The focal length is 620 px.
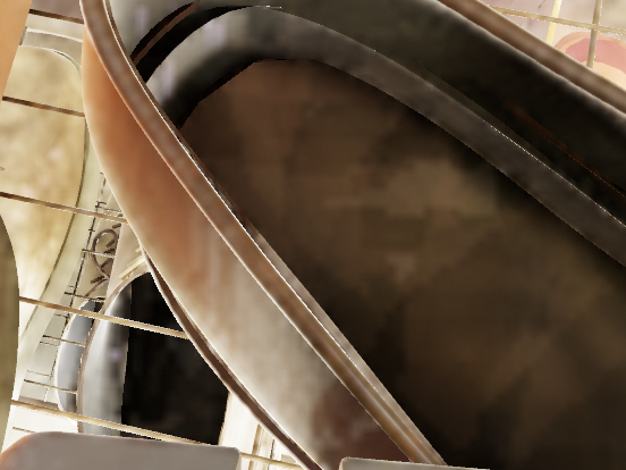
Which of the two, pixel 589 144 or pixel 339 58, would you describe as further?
pixel 339 58

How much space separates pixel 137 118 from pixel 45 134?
284 mm

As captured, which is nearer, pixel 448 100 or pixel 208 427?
pixel 448 100

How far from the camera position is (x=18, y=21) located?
162 mm

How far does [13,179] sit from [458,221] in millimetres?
257

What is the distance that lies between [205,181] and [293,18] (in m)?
0.06

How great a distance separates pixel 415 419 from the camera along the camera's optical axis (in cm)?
13.7

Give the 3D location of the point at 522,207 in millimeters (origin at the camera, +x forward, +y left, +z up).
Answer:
(146, -49, 7)

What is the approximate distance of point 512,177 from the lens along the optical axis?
0.14 m

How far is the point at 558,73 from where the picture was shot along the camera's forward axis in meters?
0.10

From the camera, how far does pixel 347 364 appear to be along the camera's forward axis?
8.7 centimetres

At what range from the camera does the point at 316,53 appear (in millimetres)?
147

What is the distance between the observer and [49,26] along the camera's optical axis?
0.40m

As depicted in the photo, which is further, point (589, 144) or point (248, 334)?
point (589, 144)

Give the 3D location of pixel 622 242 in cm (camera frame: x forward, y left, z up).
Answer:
(13.1, -6.5, -0.2)

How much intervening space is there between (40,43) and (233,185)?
705 mm

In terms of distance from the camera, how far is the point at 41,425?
67.1 centimetres
